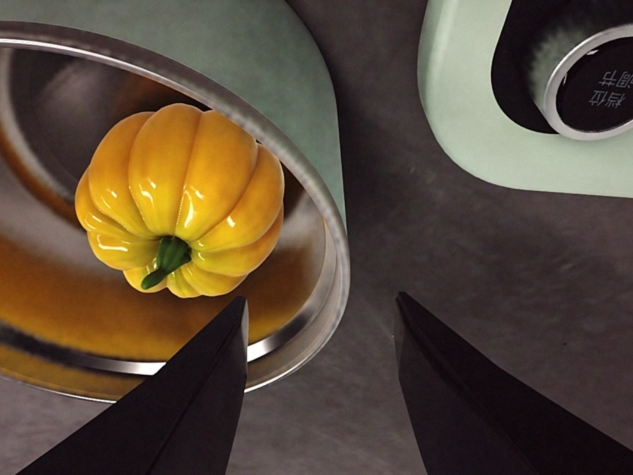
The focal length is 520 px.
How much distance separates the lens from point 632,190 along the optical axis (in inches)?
7.14

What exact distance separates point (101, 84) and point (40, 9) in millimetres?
97

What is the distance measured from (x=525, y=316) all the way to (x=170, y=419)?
0.937 feet

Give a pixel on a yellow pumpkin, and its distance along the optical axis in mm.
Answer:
(152, 180), 179 mm

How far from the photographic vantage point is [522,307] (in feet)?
1.037

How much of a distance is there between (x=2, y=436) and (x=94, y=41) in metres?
0.460

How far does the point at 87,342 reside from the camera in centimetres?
22.2

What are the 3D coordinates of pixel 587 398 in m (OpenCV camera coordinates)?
(0.203, 0.121, 0.393)

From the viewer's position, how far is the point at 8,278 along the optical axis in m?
0.214

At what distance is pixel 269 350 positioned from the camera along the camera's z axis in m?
0.209

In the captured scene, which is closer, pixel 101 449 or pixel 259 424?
pixel 101 449

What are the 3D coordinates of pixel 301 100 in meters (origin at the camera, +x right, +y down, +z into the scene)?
(-0.005, -0.040, 0.152)

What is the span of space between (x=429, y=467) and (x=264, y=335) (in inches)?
4.38

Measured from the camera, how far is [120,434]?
3.08 inches

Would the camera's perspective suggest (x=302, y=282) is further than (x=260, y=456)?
No

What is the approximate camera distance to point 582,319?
1.063ft

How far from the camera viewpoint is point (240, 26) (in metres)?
0.147

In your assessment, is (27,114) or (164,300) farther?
(164,300)
